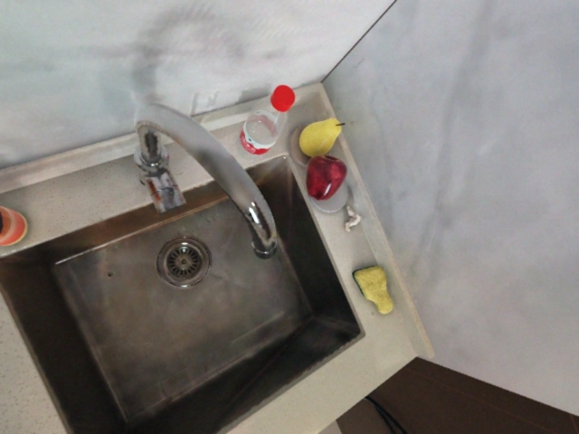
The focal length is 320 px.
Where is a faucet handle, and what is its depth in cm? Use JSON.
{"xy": [171, 200], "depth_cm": 45.5}
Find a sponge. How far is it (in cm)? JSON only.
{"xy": [377, 291], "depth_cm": 66.0}
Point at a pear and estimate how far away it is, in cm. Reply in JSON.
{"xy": [311, 142], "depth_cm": 61.0}
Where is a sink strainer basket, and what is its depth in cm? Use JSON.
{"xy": [188, 264], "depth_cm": 77.7}
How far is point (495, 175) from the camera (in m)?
0.42
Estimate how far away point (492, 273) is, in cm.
47.4
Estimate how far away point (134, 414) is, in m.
0.68
